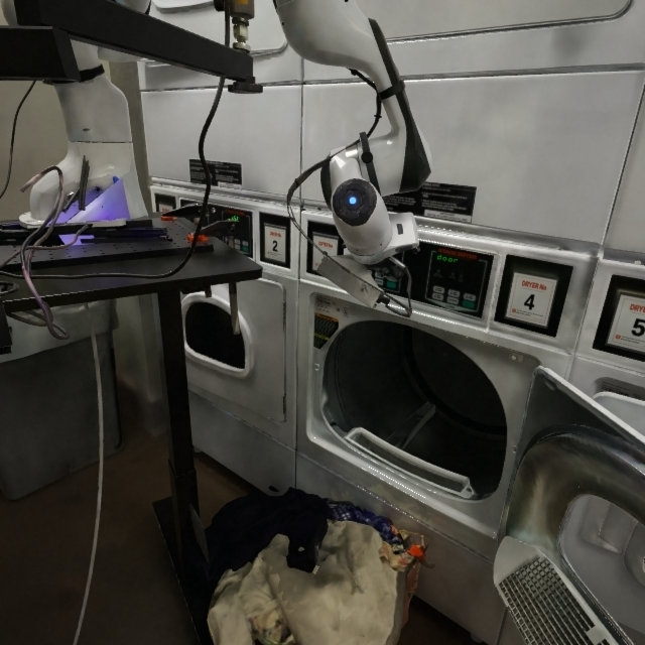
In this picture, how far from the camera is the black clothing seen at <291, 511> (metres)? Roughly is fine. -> Estimated at 1.3 m.
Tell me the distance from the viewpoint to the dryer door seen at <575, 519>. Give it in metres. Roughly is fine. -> About 0.8 m from the camera.
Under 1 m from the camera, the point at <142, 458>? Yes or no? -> No
